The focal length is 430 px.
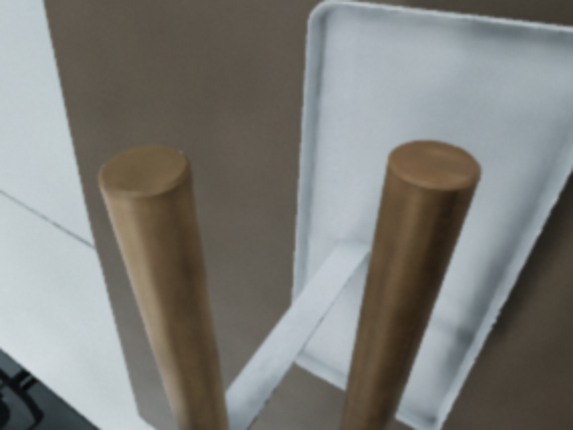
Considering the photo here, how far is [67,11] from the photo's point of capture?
1.103 feet

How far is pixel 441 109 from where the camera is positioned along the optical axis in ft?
0.568

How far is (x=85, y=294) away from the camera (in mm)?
638

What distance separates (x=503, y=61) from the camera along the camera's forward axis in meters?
0.154

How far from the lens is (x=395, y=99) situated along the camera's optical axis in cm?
18.1

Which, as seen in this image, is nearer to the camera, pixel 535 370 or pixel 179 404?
pixel 179 404

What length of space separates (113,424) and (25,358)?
0.351 metres

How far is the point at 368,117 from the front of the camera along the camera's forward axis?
0.191m

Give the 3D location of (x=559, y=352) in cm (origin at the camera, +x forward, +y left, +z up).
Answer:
(27.4, -17.0, -8.6)

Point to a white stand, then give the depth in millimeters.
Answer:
(419, 242), 75 millimeters

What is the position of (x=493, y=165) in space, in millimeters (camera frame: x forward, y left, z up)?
(175, -82, 19)

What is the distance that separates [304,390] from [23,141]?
43.2 centimetres

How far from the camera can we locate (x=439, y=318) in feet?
0.757

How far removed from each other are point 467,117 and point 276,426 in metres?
0.475

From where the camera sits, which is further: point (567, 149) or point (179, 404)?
point (567, 149)

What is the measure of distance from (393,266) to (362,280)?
168 mm

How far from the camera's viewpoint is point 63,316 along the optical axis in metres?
0.755
